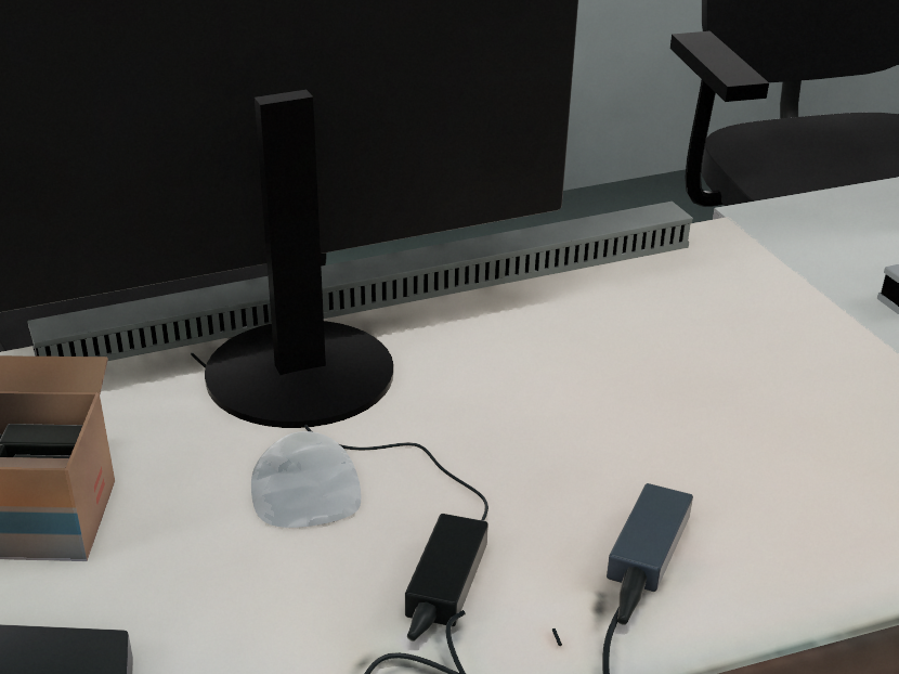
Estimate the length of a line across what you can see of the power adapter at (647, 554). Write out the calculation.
Physical span: about 4.9 cm
Endpoints: (616, 541), (668, 564)
Span in pixels = sqrt((668 - 616)^2 + (564 - 541)^2) = 57 px
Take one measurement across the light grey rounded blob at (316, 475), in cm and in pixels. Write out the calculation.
Physical span: about 10.0 cm
Endpoints: (251, 489), (355, 468)
Span in pixels = sqrt((355 - 251)^2 + (489 - 468)^2) = 106 px
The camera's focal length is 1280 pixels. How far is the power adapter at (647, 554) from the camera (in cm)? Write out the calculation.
Depth = focal length * physical span / span in pixels = 1280 * 4.9 / 57 = 110.0 cm
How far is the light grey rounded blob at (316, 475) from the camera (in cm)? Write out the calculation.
Depth = focal length * physical span / span in pixels = 1280 * 10.0 / 106 = 120.8 cm
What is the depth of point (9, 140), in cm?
112.6
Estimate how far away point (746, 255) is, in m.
1.539
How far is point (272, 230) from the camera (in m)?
1.237
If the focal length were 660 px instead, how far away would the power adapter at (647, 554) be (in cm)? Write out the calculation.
Depth = focal length * physical span / span in pixels = 660 * 4.9 / 57 = 56.7 cm
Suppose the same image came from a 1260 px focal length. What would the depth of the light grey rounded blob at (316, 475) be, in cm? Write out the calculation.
Depth = focal length * physical span / span in pixels = 1260 * 10.0 / 106 = 118.9 cm
